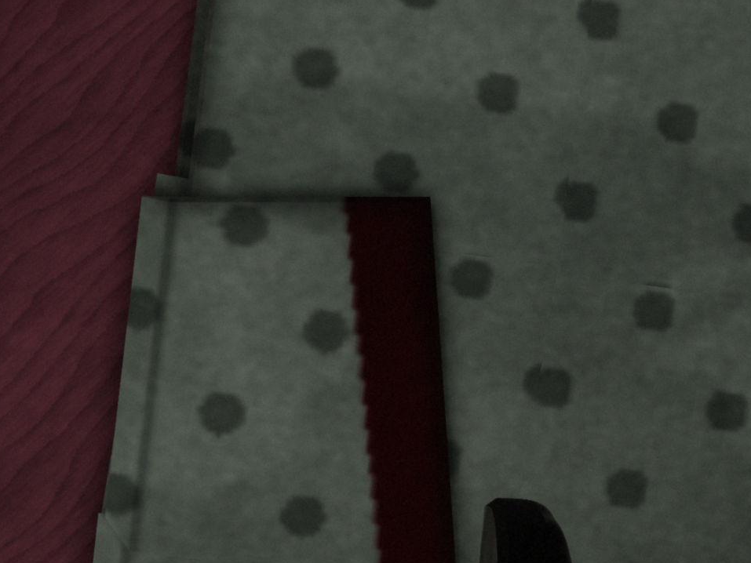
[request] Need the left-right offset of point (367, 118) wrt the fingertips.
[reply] 29 mm left
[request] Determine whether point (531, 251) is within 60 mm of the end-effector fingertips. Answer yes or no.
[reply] no
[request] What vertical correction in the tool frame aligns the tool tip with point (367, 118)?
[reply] 34 mm up
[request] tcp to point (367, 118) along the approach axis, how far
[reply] 95 mm
